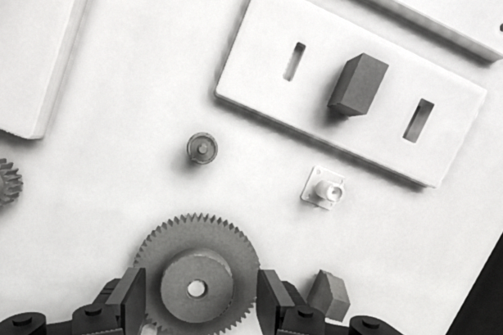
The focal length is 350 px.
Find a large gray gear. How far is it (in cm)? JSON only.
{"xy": [166, 277], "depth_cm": 15.4}
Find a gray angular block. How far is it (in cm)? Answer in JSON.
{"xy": [333, 295], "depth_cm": 15.7}
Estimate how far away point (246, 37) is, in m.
0.148
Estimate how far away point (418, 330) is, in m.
0.191
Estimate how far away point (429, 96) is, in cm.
15.9
